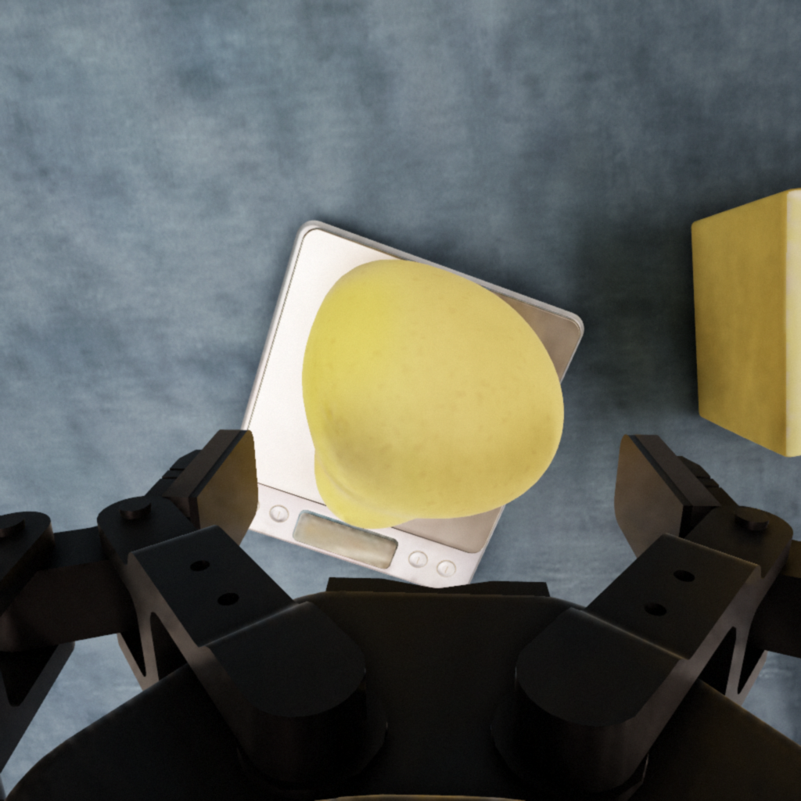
gripper axis vs the surface at <264, 488>: inside 3.4 cm? Return a boolean.
false
gripper axis vs the surface at <108, 220>: inside 5 cm? Return a boolean.
false
Should you shift left or right to be lined up with the surface at <57, 498>? Answer in a sentence.
With the gripper as reference, the surface at <57, 498> sits to the left.
How deep is the surface at <57, 498> relative to the fingertips, in the gripper's pointing direction? Answer in a sentence.
Depth-wise, along the approach, the surface at <57, 498> lies in front of the fingers by 9.0 cm.
